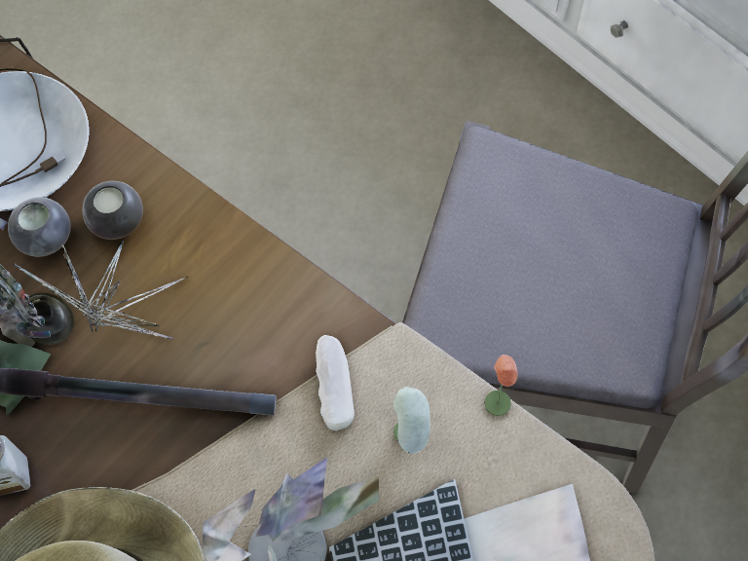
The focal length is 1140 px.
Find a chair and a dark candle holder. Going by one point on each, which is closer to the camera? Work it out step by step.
Chair: at (587, 298), depth ≈ 179.8 cm
Dark candle holder: at (104, 215), depth ≈ 144.4 cm
Comparison: 144.4 < 179.8
Closer to the camera: dark candle holder
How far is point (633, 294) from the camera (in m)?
1.800
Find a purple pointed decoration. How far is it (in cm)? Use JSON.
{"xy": [295, 532], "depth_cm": 124.6}
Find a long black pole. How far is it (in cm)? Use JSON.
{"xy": [150, 393], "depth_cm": 136.5}
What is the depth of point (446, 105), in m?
2.494
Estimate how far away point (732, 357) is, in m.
1.476
